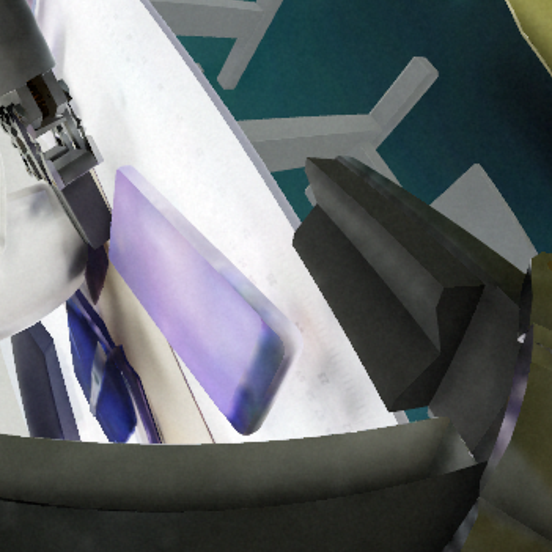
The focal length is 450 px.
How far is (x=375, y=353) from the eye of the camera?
0.230 ft

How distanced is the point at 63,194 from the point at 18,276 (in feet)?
0.25

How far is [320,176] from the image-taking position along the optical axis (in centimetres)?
9.0

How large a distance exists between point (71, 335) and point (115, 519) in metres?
0.43

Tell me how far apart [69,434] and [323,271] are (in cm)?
57.0

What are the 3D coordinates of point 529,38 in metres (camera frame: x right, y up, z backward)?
(0.264, 0.208, -0.351)

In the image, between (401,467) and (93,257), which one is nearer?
(401,467)

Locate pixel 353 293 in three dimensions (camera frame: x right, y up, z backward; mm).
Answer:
(14, -3, -81)

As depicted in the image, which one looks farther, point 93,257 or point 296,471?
point 93,257

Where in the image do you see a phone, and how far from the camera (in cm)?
(197, 301), 22.2 cm

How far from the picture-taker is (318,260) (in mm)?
94

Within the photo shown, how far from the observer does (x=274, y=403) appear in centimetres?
20.8

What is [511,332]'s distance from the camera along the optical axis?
51 millimetres

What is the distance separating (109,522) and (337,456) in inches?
0.61

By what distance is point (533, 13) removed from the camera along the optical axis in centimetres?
33.7

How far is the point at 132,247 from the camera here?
0.865 feet

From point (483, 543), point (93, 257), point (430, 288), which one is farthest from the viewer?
point (93, 257)

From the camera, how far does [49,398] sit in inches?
20.42
